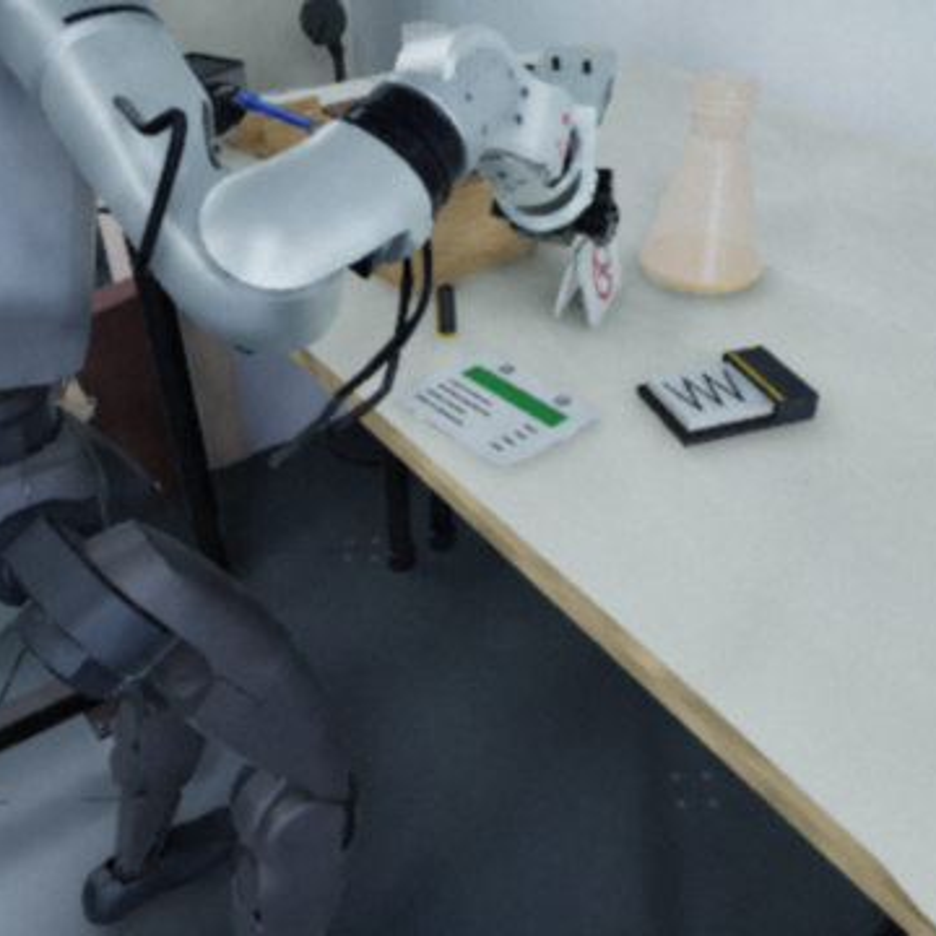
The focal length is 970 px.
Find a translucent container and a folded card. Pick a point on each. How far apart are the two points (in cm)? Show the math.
Translucent container: at (700, 185), depth: about 76.2 cm
Folded card: at (599, 271), depth: about 75.8 cm
Offset across the image: about 10.6 cm
Depth offset = 76.2 - 75.8 = 0.4 cm
Distance = sqrt(offset across the image^2 + depth offset^2) = sqrt(10.6^2 + 0.4^2) = 10.6 cm
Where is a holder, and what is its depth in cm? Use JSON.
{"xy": [757, 370], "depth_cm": 66.4}
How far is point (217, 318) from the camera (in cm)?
40.8
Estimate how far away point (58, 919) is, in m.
1.164
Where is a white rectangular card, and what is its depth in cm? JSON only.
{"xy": [490, 417], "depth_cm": 64.2}
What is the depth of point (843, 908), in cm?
119.7
